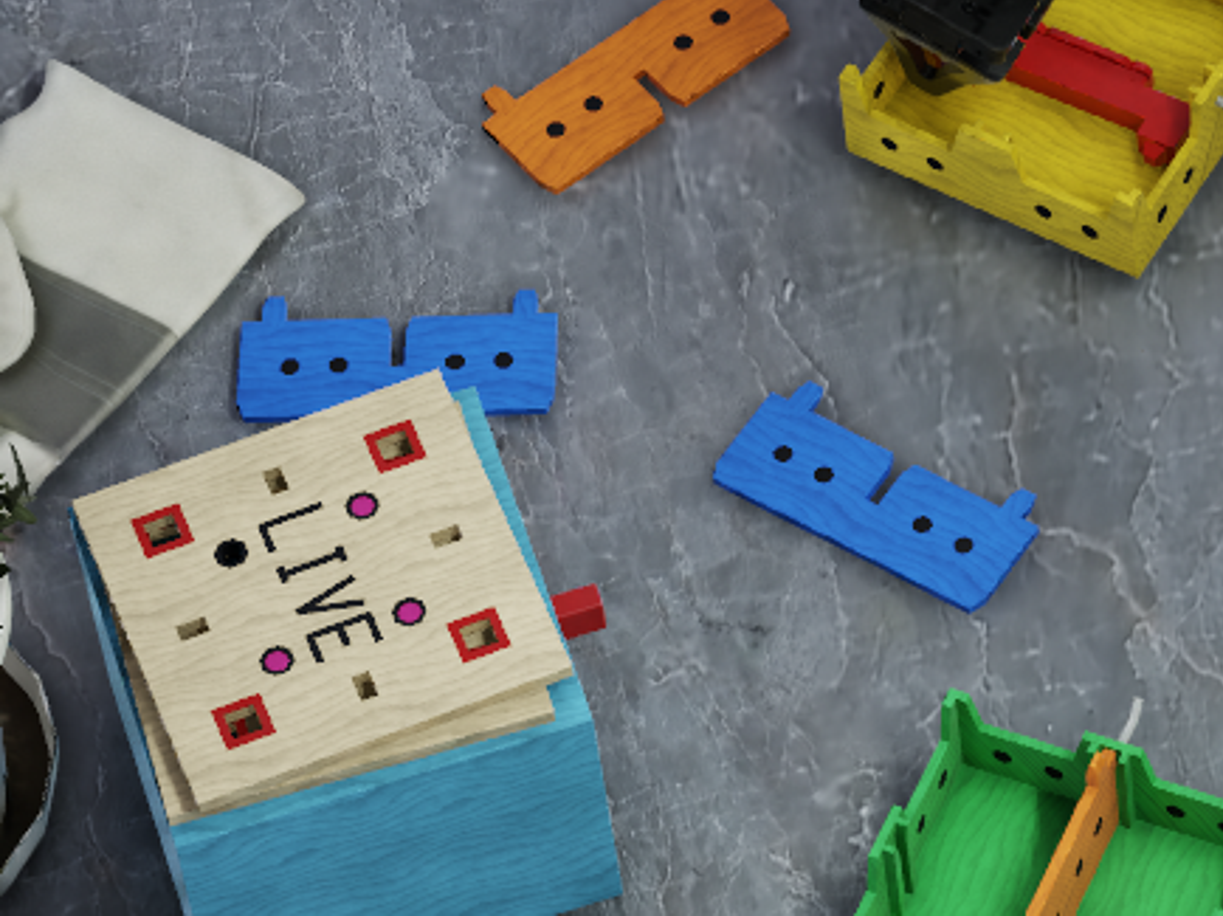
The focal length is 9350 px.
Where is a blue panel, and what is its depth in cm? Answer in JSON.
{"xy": [793, 449], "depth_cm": 382.0}
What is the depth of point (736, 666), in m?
3.77
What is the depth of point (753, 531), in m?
3.80
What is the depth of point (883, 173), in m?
3.91
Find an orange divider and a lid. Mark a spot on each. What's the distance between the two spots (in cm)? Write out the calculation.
Orange divider: at (587, 88), depth ≈ 393.2 cm
Lid: at (291, 542), depth ≈ 363.1 cm
Offset across the image ≈ 19.5 cm
Depth offset = 393.2 - 363.1 = 30.1 cm
Total distance = √(offset across the image² + depth offset²) = √(19.5² + 30.1²) = 35.9 cm
